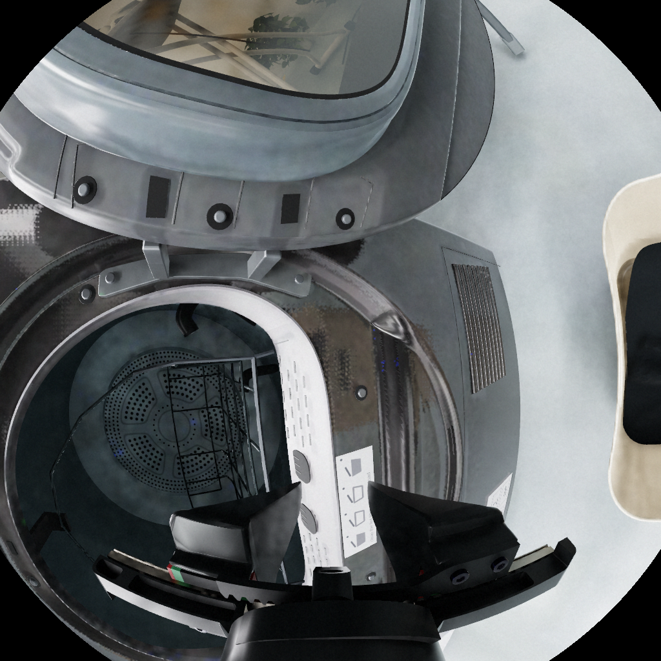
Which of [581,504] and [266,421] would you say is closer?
[581,504]

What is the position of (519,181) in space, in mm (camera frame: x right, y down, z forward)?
(328, -259, 343)

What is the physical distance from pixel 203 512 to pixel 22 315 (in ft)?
0.592

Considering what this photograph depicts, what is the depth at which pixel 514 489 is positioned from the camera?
0.358 meters

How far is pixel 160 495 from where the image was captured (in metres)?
0.509

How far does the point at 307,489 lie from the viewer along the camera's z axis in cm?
24.9

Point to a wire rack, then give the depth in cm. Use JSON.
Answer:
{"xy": [261, 445], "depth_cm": 25.7}

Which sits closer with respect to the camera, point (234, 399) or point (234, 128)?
point (234, 128)

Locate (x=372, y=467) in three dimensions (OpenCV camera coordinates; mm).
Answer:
(40, 131, 236)

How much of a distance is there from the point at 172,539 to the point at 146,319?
1.745 feet

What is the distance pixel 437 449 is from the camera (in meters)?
0.254

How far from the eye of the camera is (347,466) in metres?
0.223

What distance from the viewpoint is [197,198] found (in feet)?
0.352

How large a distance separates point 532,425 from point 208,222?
0.506 metres

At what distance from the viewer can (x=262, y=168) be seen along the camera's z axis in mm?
110

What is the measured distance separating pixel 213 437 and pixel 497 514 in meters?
0.668

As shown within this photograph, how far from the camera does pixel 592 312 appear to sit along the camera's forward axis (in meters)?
0.267

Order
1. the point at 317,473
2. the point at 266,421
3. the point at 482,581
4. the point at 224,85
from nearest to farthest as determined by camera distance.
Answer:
the point at 482,581
the point at 224,85
the point at 317,473
the point at 266,421
